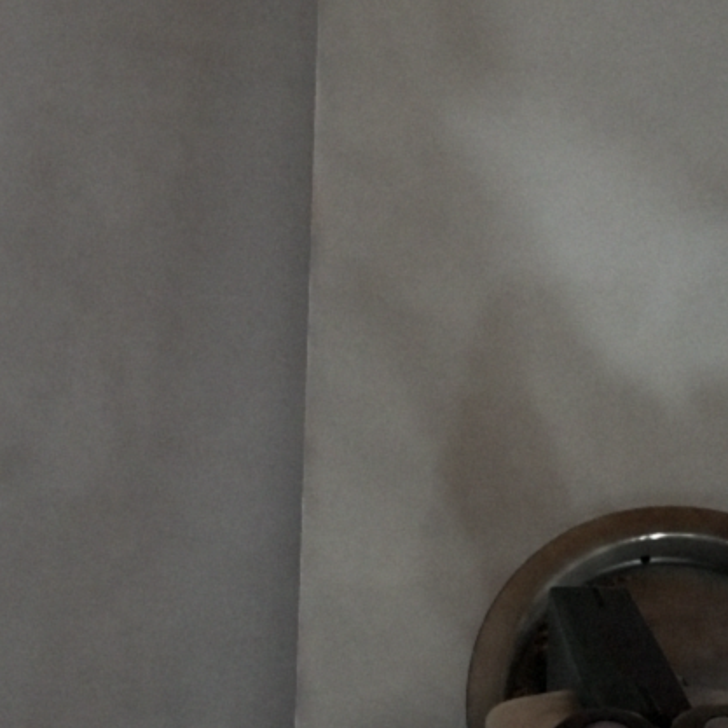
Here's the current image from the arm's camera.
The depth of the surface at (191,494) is 23 cm.
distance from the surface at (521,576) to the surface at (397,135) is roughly 9 cm
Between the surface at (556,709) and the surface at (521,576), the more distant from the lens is the surface at (521,576).
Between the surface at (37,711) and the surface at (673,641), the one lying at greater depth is the surface at (37,711).
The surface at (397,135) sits 22 cm from the camera.
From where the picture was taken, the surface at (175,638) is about 21 cm away.
